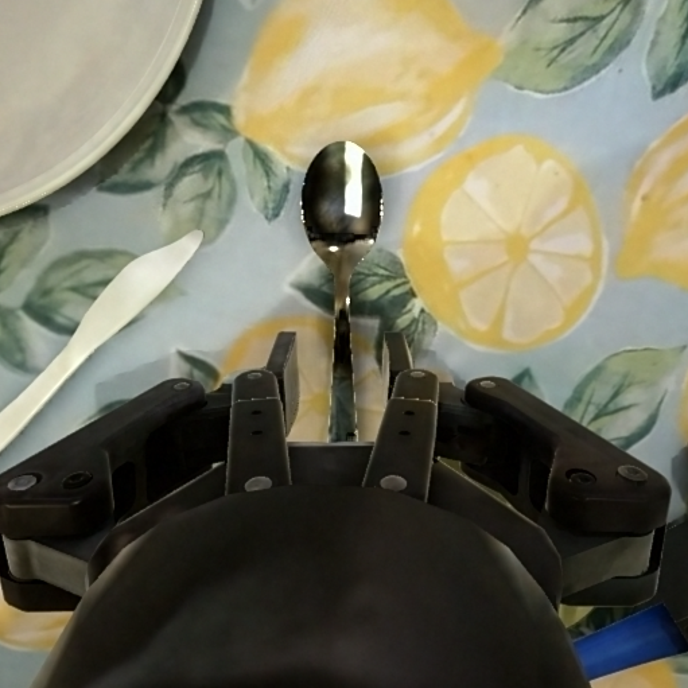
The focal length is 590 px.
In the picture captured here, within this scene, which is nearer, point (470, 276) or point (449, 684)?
point (449, 684)

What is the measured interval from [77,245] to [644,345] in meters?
0.22

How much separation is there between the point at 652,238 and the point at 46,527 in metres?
0.21

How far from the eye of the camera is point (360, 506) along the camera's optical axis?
0.243 ft

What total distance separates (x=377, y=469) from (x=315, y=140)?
0.442 feet

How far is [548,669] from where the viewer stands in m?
0.06

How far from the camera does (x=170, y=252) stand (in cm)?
21.9

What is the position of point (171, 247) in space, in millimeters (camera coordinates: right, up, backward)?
(-63, 36, -219)

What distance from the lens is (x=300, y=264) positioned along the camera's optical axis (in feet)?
0.72

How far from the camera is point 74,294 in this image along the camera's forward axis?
8.90 inches

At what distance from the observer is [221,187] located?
0.701ft

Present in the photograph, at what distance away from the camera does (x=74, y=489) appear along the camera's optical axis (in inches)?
4.64

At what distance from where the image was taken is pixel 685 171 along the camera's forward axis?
0.21 m

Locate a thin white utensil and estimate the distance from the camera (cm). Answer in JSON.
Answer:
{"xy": [109, 314], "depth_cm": 22.5}

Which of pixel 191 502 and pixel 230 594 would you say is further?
pixel 191 502

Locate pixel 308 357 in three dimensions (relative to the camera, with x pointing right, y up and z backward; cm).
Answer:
(-1.3, -0.5, -23.1)

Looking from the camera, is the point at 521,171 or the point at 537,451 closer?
the point at 537,451

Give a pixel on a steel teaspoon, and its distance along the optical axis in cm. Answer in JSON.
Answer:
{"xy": [350, 193], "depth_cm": 20.4}

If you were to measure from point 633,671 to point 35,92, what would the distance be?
0.33 metres
